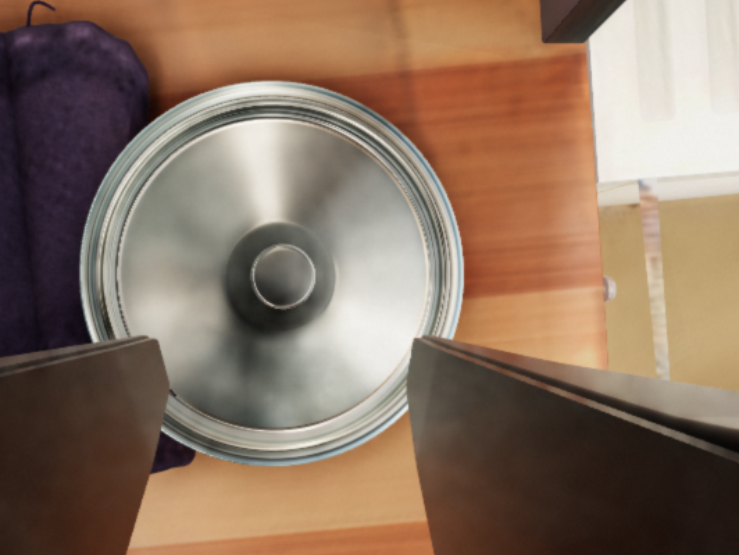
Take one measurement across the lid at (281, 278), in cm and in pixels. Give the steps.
Actual span ≈ 9.4 cm
Edges: (155, 119), (394, 421)
Span in the image = sqrt((394 - 155)^2 + (421 - 119)^2) = 385 px
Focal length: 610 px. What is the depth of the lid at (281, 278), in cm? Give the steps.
Distance from the camera = focal length * actual span / span in the image = 610 * 9.4 / 385 = 14.9 cm
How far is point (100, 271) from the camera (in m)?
0.143
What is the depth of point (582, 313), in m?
0.159
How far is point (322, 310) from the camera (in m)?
0.150
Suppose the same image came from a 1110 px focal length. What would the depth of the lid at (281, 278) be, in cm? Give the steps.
Distance from the camera = focal length * actual span / span in the image = 1110 * 9.4 / 385 = 27.1 cm
